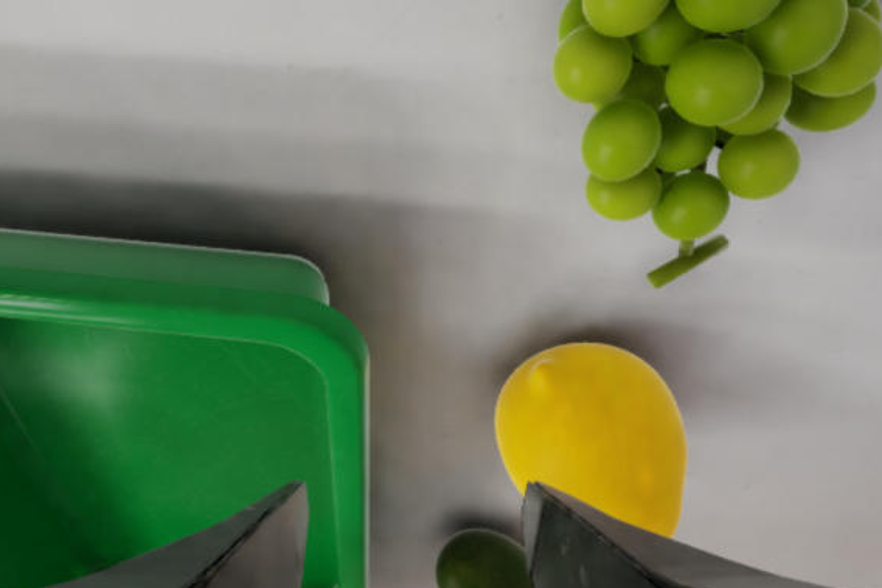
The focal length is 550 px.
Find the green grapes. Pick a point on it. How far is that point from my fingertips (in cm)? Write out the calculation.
Where the fingertips would meet: at (412, 476), depth ≈ 11.9 cm
Green grapes: at (646, 8), depth ≈ 11.1 cm
Ahead = object depth − fingertip depth = 11.1 − 11.9 = -0.8 cm
Right of the fingertips ≈ 4.7 cm
Down from the fingertips ≈ -9.8 cm
Straight-line distance = √(ahead² + right² + down²) = √((-0.8)² + 4.7² + (-9.8)²) = 10.9 cm
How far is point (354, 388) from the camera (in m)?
0.18
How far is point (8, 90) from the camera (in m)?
0.20
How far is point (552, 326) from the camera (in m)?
0.24
